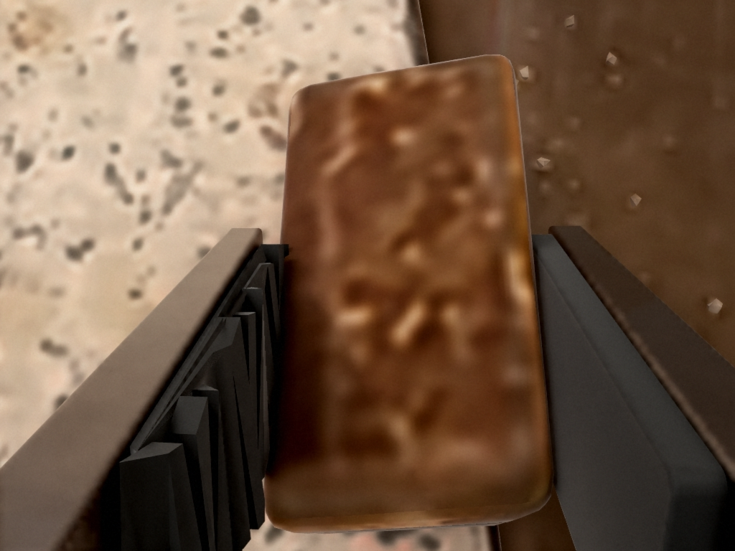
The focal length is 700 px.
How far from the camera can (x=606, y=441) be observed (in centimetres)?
5.1

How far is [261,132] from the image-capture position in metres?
0.120

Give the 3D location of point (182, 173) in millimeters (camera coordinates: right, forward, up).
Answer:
(-31, 118, 17)

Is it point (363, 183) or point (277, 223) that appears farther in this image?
point (277, 223)

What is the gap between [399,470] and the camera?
0.069 metres

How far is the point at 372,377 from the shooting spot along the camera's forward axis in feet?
0.239

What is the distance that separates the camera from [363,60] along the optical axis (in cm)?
12.3

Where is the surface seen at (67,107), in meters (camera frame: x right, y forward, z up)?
(-0.052, 0.121, 0.029)

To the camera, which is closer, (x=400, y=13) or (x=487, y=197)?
(x=487, y=197)

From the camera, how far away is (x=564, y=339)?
6.3cm

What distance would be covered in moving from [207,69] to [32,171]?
34mm

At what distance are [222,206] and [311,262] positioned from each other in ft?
0.139

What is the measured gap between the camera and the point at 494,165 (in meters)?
0.079

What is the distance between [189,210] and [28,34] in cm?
4.5

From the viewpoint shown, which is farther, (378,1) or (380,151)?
(378,1)

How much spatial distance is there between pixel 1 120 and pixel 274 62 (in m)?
0.048

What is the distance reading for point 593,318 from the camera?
59 millimetres

